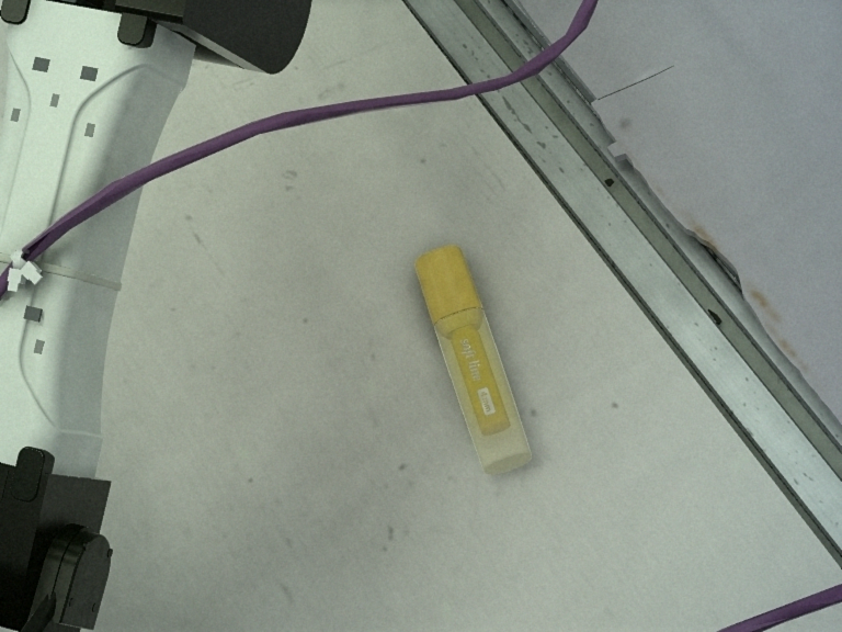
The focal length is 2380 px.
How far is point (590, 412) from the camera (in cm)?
110.5
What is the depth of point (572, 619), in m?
1.056
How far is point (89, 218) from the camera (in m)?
0.921
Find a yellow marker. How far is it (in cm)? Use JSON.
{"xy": [470, 377], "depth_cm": 110.6}
